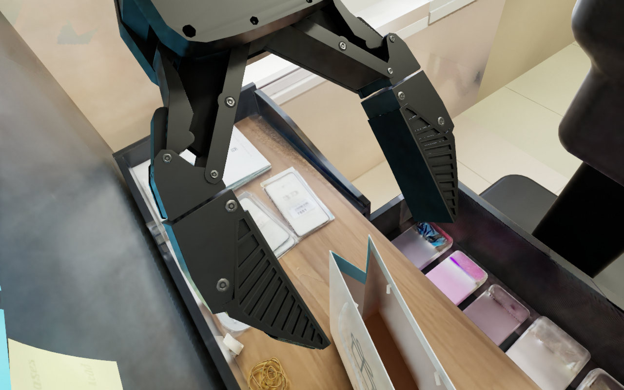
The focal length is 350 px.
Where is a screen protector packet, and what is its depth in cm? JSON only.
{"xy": [284, 194], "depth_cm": 70.9}
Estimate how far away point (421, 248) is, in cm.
74.6
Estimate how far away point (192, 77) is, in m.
0.13
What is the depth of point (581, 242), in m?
0.74
